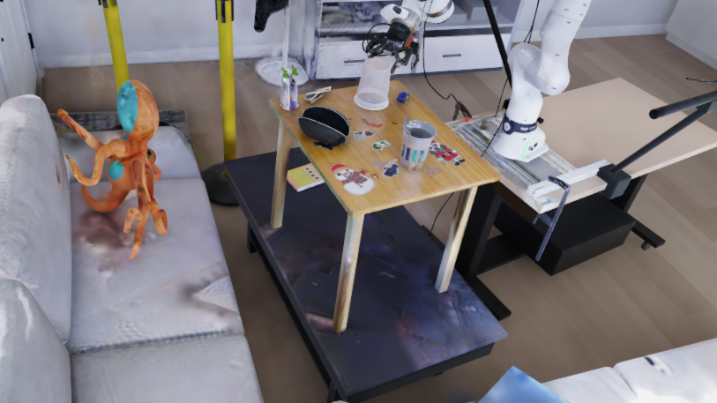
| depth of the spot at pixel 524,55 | 2.09 m |
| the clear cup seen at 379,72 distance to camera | 1.91 m |
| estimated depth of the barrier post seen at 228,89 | 2.73 m |
